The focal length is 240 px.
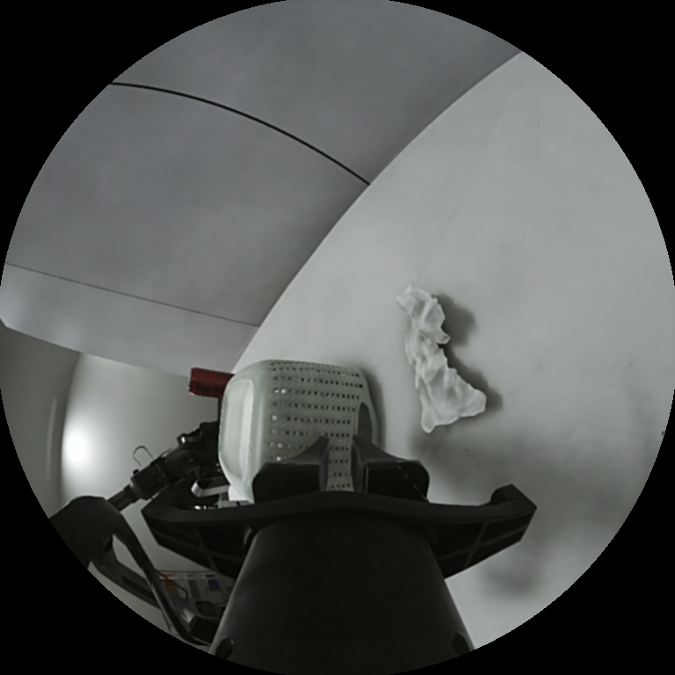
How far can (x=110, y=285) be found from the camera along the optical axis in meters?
0.317

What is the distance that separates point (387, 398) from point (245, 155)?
12.86 inches

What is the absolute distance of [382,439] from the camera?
19.0 centimetres

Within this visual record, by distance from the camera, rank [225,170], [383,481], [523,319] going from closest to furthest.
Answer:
[383,481] → [523,319] → [225,170]

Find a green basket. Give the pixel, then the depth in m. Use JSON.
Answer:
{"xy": [243, 457], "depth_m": 0.166}

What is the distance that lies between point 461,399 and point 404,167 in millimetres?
272

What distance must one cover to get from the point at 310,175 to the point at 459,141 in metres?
0.194

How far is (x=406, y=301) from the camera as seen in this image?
6.39 inches

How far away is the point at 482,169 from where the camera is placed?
0.145 meters

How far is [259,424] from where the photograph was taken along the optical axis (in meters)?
0.155

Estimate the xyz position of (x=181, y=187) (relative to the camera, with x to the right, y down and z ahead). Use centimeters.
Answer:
(-21.5, -20.6, 22.7)

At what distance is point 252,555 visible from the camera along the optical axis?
0.121 ft

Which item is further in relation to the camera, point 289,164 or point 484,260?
point 289,164

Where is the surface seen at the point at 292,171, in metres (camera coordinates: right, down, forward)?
(-0.060, -0.220, 0.254)

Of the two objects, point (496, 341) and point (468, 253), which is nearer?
point (496, 341)

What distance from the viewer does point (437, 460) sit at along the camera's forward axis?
144mm

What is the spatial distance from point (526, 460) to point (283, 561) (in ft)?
0.462

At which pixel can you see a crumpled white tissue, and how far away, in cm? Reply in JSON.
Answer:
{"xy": [427, 312], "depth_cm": 14.3}

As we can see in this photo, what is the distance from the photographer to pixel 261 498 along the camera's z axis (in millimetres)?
67
